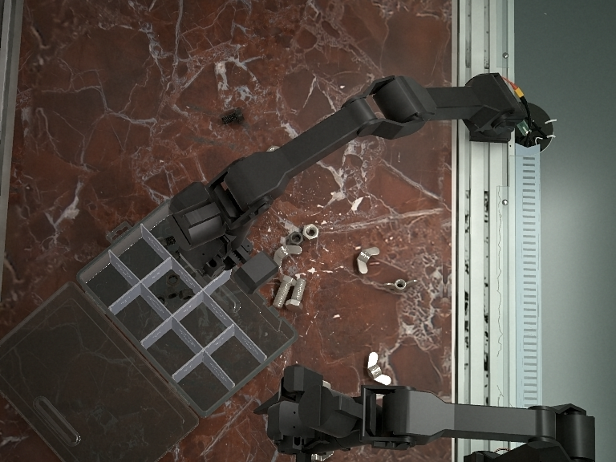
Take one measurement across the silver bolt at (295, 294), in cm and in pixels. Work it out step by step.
True span ≈ 5.1 cm
Edges: (293, 311), (297, 279)
Span in pixels = sqrt((297 - 293)^2 + (311 - 279)^2) = 32 px
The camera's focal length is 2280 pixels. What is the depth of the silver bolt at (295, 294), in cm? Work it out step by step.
Depth = focal length * true span / span in pixels = 2280 * 5.1 / 32 = 363.4 cm
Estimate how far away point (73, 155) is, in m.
3.585
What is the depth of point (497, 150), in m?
3.632
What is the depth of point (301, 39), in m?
3.677
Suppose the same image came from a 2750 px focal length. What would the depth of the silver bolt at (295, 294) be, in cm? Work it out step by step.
Depth = focal length * true span / span in pixels = 2750 * 5.1 / 32 = 438.3 cm
